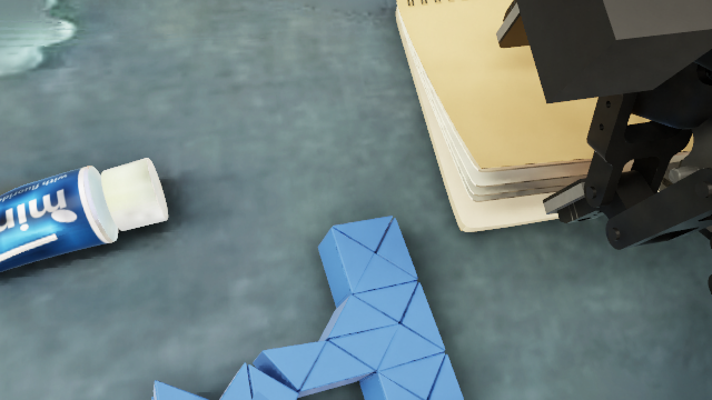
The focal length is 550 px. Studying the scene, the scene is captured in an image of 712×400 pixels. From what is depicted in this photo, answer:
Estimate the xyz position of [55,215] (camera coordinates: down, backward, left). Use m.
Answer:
(0.006, -0.236, 0.128)

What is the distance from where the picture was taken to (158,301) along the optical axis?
0.256 meters

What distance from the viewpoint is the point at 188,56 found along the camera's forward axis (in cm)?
31.0

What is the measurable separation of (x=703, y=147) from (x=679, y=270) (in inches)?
5.72

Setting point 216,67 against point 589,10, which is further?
point 216,67

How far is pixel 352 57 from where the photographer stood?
321mm

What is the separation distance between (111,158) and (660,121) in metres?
0.245

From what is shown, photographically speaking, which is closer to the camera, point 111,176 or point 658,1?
point 658,1

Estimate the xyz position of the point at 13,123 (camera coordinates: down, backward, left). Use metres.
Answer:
(-0.039, -0.284, 0.175)

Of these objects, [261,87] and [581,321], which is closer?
[581,321]

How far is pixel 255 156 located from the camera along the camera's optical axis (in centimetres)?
29.0

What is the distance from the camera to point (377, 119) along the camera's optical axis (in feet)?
1.005

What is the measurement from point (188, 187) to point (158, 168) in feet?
0.062

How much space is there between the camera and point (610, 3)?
0.305 feet

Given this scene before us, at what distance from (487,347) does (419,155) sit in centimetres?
10.5

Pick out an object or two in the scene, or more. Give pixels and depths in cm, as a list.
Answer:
- blue snake puzzle (386,311): 23.8 cm

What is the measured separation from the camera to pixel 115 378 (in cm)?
24.2

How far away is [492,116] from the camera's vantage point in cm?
27.1
